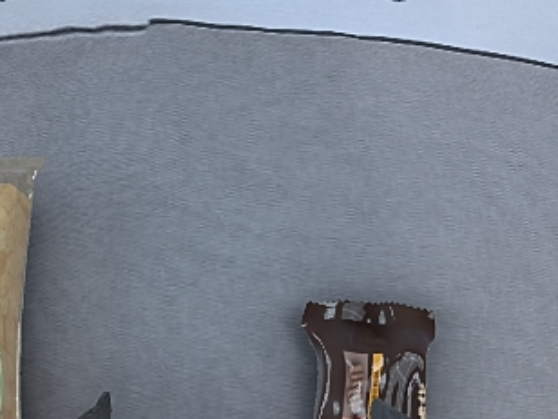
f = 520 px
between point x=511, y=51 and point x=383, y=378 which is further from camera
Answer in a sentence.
I'd go with point x=511, y=51.

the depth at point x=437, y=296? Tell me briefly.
Roughly 20.9 centimeters.

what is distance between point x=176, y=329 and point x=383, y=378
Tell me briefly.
8.0 centimeters

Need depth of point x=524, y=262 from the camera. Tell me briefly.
22.1 centimeters or so.

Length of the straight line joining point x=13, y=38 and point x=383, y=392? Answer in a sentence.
I'd say 24.0 centimeters.

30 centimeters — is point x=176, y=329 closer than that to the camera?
Yes

